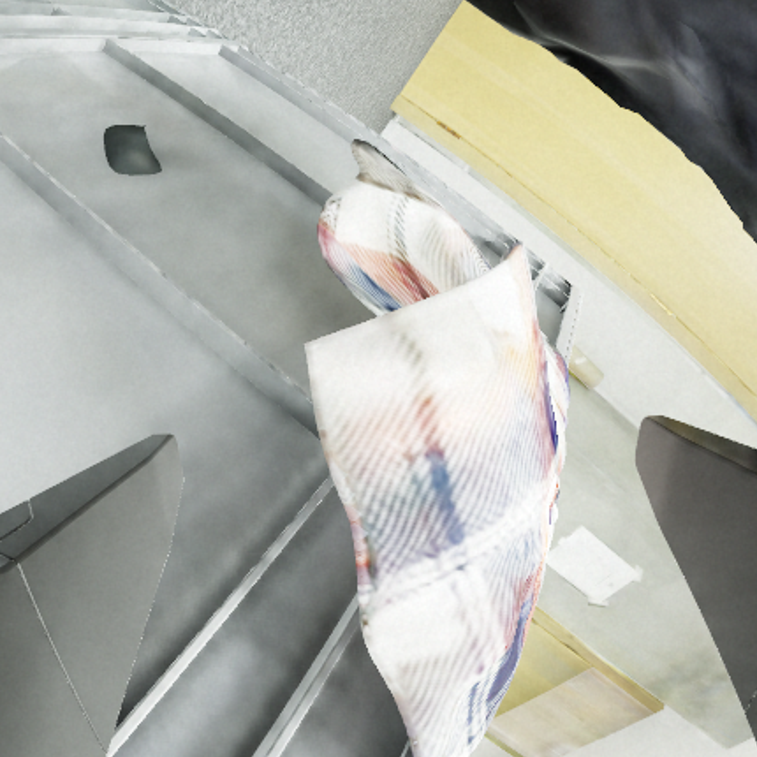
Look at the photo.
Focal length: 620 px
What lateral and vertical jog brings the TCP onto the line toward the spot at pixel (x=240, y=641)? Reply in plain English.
For the TCP to aim directly at the spot at pixel (x=240, y=641), the required in-plane correction is 4 cm to the left and 7 cm down.
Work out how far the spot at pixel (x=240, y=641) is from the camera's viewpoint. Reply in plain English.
The z-distance from the camera to the spot at pixel (x=240, y=641) is 16 cm.
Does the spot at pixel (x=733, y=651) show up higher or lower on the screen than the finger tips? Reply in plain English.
In the photo, the spot at pixel (x=733, y=651) appears lower than the finger tips.
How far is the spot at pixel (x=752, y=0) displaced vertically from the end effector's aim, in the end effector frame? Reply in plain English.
In the gripper's frame, the spot at pixel (x=752, y=0) sits relative to its pointing line, up or down, at 14 cm up.
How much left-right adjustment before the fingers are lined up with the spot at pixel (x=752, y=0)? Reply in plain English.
The side-to-side move that centers the gripper on the spot at pixel (x=752, y=0) is 18 cm to the right.
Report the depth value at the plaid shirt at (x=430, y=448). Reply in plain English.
The plaid shirt at (x=430, y=448) has a depth from the camera of 12 cm.
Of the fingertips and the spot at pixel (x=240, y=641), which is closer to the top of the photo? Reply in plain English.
The fingertips are closer to the top edge than the spot at pixel (x=240, y=641).
